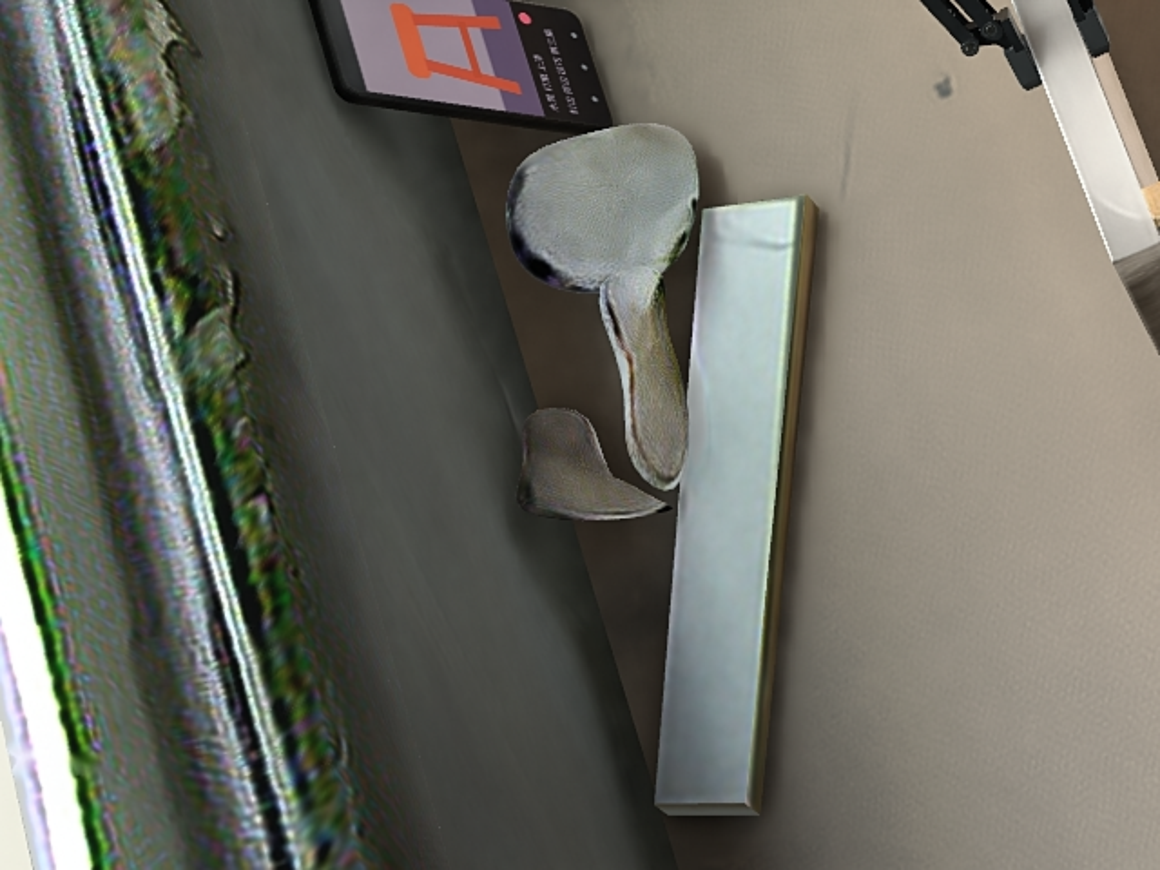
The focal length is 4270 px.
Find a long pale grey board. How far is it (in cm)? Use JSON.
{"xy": [751, 504], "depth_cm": 192.2}
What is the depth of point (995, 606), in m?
1.88
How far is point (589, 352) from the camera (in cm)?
200.7
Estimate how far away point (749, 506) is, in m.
1.92
